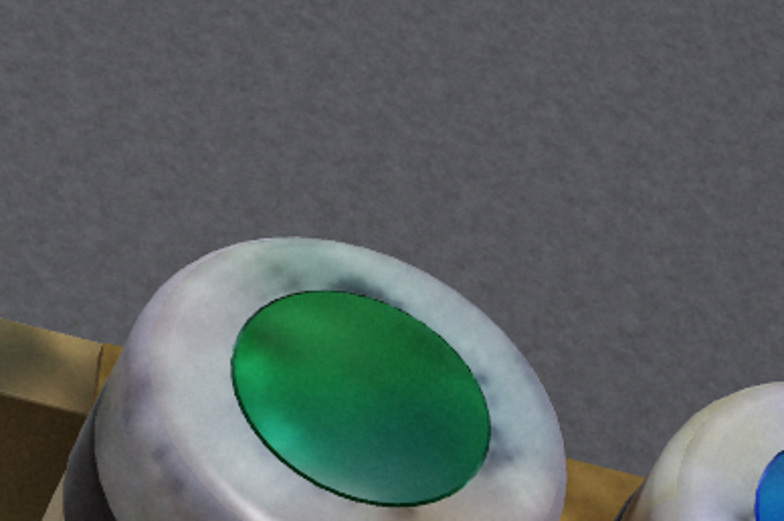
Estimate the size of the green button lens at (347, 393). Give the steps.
Physical size ≈ 3.9 cm
Edge pixels: (239, 339), (480, 459)
Size in the image = √((480 − 239)² + (459 − 339)²) = 269 px
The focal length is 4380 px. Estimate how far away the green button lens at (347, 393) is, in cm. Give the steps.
Depth = focal length × physical size / size in the image = 4380 × 3.9 / 269 = 63.5 cm
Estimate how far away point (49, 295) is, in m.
2.408
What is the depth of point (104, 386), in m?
0.659
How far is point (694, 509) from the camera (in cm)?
64.7
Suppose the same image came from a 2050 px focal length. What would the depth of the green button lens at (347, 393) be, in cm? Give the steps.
Depth = focal length × physical size / size in the image = 2050 × 3.9 / 269 = 29.7 cm
